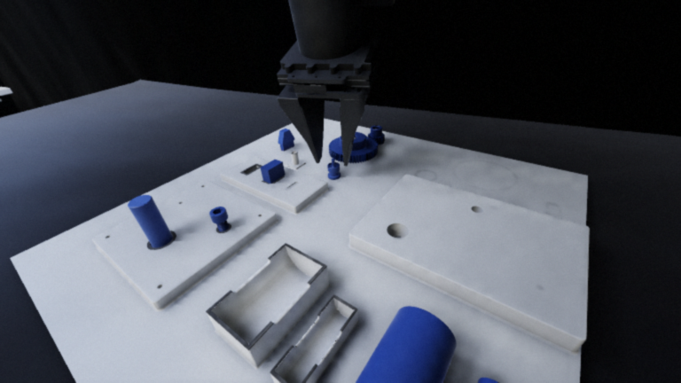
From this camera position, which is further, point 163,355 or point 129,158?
point 129,158

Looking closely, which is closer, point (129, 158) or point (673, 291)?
point (673, 291)

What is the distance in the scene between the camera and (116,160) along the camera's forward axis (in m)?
0.396

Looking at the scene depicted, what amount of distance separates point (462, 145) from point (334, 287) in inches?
10.94

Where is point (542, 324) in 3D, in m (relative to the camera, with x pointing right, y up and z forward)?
(0.112, -0.074, 0.157)

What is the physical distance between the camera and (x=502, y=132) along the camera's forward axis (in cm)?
40.6

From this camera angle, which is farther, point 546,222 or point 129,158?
point 129,158

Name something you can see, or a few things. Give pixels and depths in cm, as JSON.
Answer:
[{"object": "small blue bolt", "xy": [222, 222], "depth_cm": 23.4}, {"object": "blue peg", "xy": [157, 231], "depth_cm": 22.1}]

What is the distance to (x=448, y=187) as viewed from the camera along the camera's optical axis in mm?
266

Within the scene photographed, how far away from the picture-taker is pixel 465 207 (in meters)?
0.241

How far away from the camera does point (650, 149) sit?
1.133ft

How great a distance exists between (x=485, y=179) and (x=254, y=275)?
0.805ft

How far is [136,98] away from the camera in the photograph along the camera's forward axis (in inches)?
25.94

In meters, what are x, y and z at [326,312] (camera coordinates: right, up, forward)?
(-0.008, -0.074, 0.174)

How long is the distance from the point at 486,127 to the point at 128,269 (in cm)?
45.9

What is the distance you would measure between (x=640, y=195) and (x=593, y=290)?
15.6cm

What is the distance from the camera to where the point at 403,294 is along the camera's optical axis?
190 mm

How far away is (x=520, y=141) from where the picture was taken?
0.381 m
